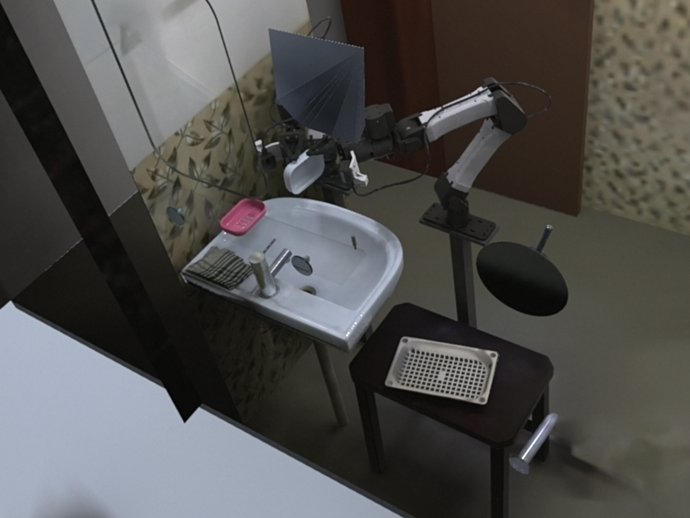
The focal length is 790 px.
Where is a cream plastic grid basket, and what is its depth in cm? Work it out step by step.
Position in the image: (417, 367)
Edge pixels: (393, 360), (492, 379)
Size in pixels = √((492 - 393)² + (379 - 360)²) = 101 px
True size ≈ 27.6 cm
Depth = focal length · true size / size in pixels = 790 · 27.6 / 101 = 215.9 cm
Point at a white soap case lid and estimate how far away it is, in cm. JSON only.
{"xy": [310, 169], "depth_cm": 195.9}
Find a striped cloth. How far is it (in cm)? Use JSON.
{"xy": [234, 274], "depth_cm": 214.8}
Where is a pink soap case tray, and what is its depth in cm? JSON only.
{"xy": [230, 223], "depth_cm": 193.1}
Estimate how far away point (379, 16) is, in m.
3.102
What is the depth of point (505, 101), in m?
1.862
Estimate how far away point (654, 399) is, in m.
2.579
